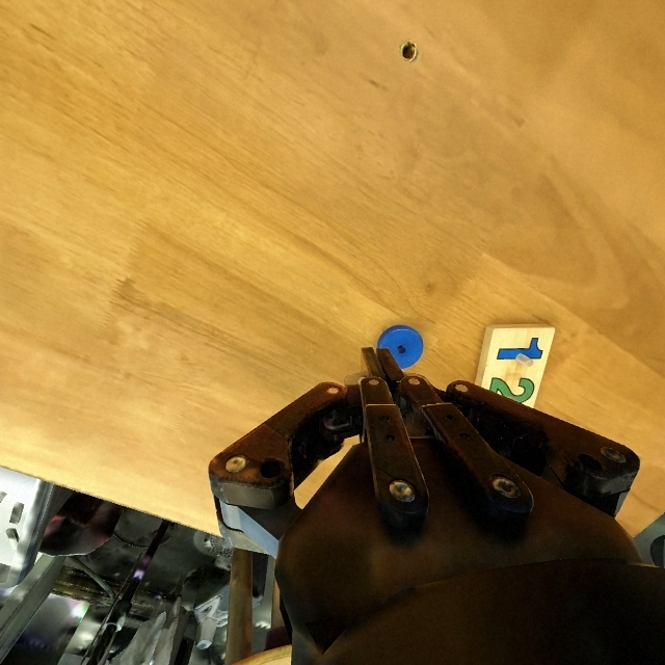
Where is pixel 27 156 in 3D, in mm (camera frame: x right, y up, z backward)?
(-196, 113, -187)

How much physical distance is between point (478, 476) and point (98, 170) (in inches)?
10.52

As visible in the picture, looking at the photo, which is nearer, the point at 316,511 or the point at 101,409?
the point at 316,511

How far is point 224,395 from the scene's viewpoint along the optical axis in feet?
0.84

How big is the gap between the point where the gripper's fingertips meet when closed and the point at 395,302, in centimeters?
8.3

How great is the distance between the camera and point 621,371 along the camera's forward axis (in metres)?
0.27

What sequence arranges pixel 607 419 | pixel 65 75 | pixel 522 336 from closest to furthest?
pixel 65 75 < pixel 522 336 < pixel 607 419

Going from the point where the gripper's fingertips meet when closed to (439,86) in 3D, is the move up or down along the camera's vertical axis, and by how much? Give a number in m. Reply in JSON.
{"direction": "up", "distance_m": 0.177}

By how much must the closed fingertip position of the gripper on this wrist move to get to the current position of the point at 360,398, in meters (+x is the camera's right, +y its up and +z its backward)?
(-0.012, -0.010, 0.048)

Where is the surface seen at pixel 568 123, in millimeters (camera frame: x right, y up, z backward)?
(163, 144, -200)

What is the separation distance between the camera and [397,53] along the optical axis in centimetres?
18.1

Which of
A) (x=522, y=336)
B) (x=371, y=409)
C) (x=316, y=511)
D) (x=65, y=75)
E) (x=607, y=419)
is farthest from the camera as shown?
(x=607, y=419)

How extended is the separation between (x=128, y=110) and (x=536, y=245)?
0.30 metres

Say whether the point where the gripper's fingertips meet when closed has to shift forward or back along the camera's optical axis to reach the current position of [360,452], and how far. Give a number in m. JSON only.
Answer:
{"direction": "back", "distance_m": 0.081}

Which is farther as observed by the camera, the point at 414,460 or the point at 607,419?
the point at 607,419

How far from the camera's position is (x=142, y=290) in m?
0.22

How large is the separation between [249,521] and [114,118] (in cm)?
24.2

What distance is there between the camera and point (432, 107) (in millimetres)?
192

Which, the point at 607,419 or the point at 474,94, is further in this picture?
the point at 607,419

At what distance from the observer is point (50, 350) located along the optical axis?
232 millimetres

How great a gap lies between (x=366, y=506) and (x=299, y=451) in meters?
0.04

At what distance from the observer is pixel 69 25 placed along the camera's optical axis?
0.17 m

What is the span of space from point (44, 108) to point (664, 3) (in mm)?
390

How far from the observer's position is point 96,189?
0.20 m

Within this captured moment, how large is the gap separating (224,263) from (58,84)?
0.448 feet

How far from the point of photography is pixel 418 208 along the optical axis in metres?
0.21

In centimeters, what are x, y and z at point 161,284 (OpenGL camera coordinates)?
(-12.9, 3.6, -22.0)
